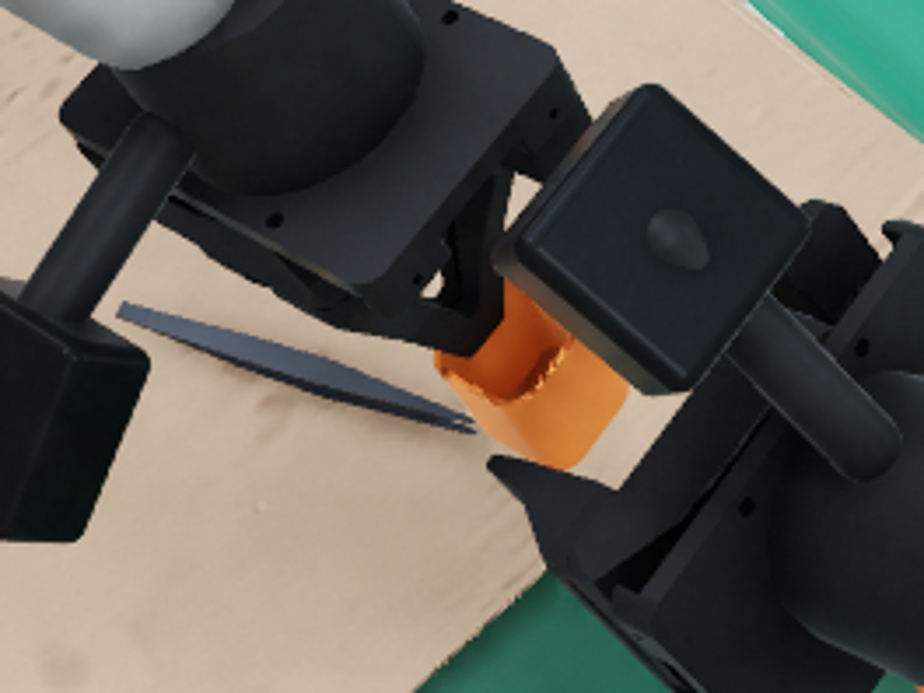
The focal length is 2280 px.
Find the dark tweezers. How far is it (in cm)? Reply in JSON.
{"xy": [264, 351], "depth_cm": 68.0}
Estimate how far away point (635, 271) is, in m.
0.399
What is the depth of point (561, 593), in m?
0.658
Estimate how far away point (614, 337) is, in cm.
39.9
